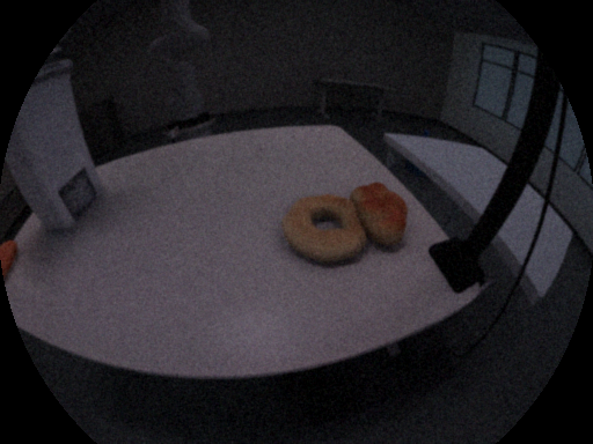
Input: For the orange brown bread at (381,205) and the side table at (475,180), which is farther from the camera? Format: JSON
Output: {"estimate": "side table"}
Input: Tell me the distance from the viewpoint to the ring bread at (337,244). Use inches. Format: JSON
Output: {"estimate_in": 8.2}
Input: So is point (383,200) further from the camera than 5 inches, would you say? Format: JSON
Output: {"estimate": true}
